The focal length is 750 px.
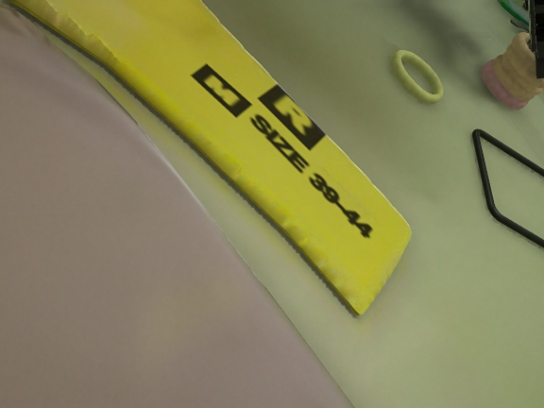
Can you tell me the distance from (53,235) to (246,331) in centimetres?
6.4

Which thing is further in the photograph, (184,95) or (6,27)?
(184,95)

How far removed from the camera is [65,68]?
26.0cm

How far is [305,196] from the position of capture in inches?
12.47

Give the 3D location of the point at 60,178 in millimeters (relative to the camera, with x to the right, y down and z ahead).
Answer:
(-60, -7, 214)

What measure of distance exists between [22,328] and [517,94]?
0.424m

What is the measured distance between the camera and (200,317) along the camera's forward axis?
0.702 feet

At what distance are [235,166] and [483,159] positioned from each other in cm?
20.1

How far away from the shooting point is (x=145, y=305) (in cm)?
20.2

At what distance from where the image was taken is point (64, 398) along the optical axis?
0.556 ft

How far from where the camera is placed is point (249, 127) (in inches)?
12.64

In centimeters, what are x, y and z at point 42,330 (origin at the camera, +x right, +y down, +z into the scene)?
(-5.4, 3.0, 17.8)

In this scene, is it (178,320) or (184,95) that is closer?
(178,320)

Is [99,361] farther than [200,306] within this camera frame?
No

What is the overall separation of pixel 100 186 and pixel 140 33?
0.370 ft

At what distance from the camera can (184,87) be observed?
1.019 ft

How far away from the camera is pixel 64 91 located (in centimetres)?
24.6
